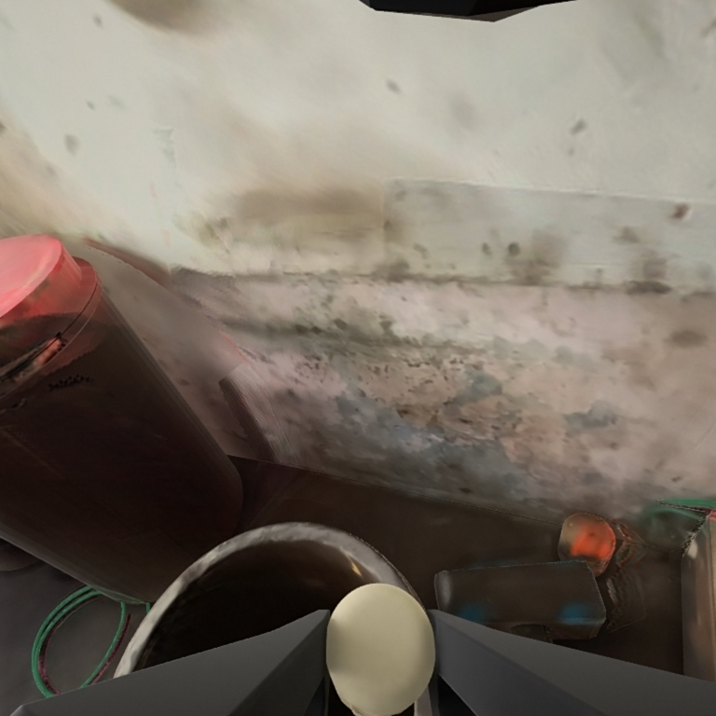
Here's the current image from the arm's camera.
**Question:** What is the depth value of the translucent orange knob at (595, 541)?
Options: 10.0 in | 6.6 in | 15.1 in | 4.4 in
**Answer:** 10.0 in

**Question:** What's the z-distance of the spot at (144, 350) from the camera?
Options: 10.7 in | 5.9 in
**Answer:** 10.7 in

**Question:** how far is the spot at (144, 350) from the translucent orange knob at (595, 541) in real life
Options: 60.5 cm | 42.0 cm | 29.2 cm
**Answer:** 29.2 cm

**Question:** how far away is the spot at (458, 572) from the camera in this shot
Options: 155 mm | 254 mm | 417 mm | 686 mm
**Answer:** 254 mm

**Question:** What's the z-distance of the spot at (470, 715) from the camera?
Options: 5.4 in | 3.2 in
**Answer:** 3.2 in

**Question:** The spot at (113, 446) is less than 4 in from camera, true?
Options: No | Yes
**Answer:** No

